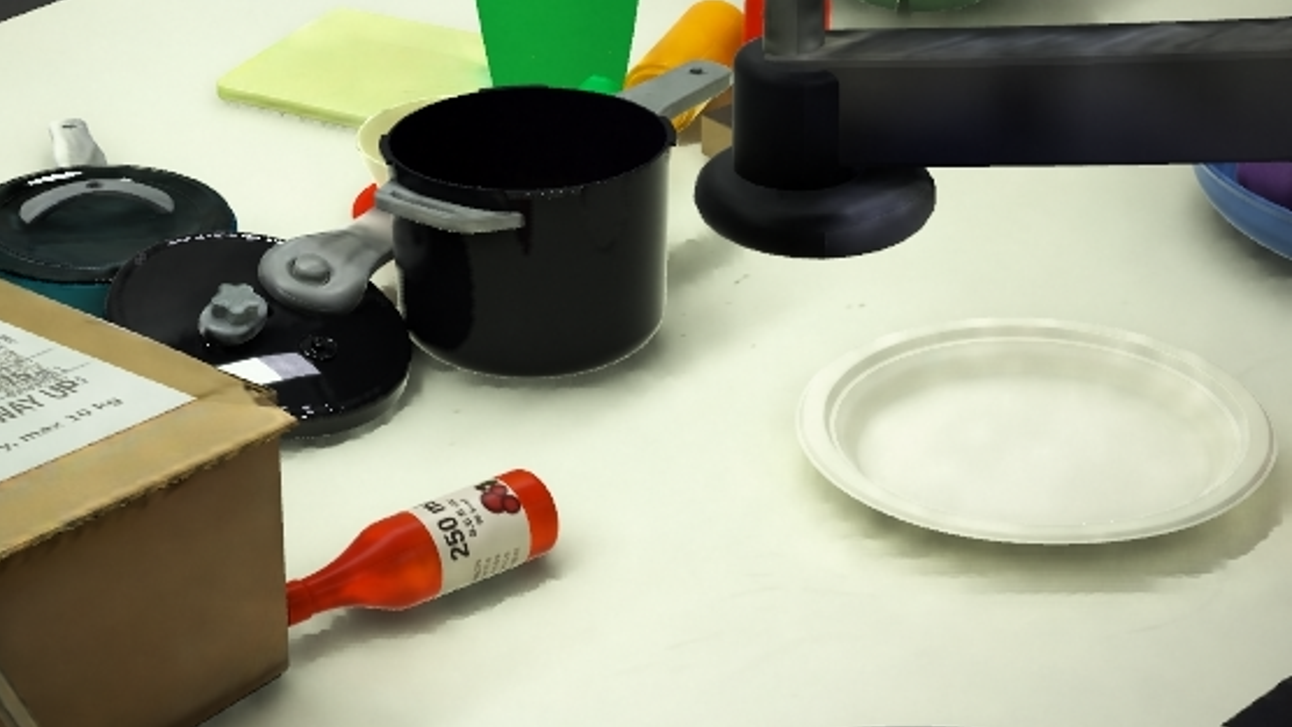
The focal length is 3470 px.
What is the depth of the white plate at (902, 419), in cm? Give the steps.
Actual size ≈ 17.8 cm
Edges: (797, 430), (1277, 430)
Apparent size = 1277 - 797 = 480 px
Depth = focal length × actual size / apparent size = 3470 × 17.8 / 480 = 128.7 cm
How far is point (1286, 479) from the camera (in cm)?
129.0
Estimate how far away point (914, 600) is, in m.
1.22
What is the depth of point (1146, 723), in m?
1.14
